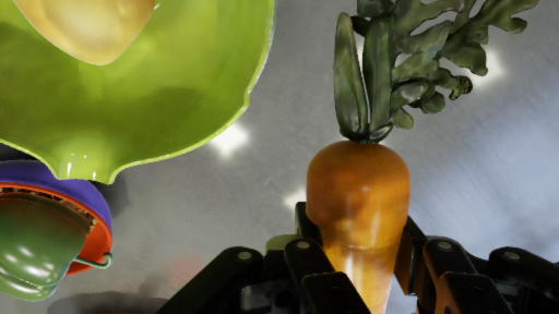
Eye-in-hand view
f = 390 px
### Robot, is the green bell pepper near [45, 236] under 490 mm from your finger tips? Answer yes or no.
Yes.

